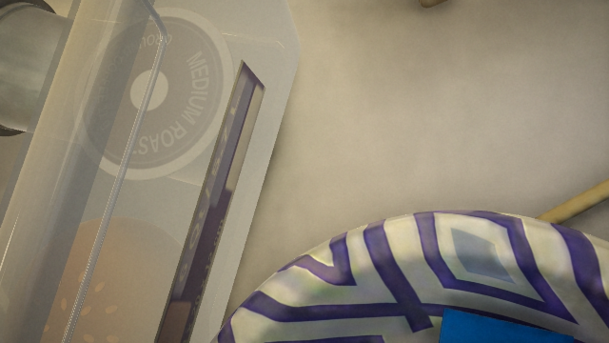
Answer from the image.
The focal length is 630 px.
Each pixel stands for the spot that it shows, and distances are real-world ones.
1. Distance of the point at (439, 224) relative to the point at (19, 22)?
148 mm.
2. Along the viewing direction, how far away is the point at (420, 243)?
143 mm.
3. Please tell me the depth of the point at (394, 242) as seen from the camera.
145 mm.
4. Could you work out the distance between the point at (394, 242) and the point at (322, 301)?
24 mm.
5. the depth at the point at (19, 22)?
201 mm.
